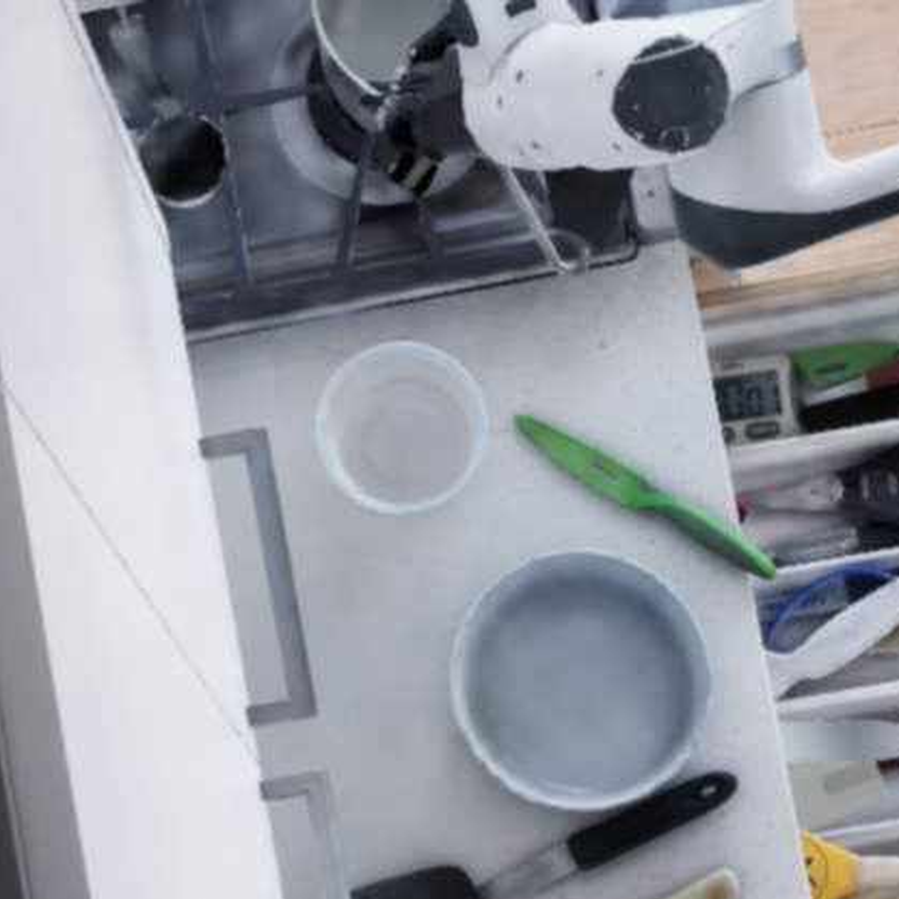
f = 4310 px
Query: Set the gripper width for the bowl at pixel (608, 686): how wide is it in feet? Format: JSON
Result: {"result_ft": 0.6}
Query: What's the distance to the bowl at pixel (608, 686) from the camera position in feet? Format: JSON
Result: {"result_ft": 9.7}
